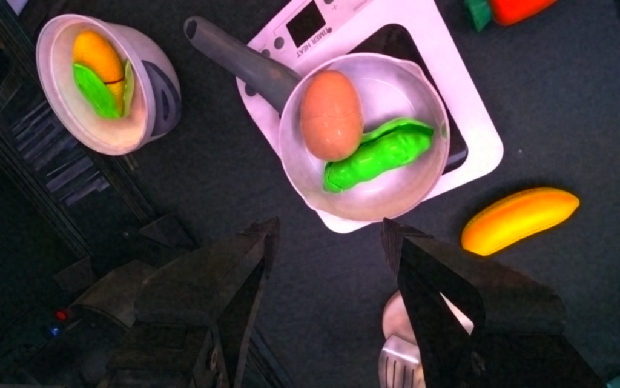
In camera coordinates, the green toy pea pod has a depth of 7.8 inches.
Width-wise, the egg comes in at 1.6 inches.
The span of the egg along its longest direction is 2.3 inches.
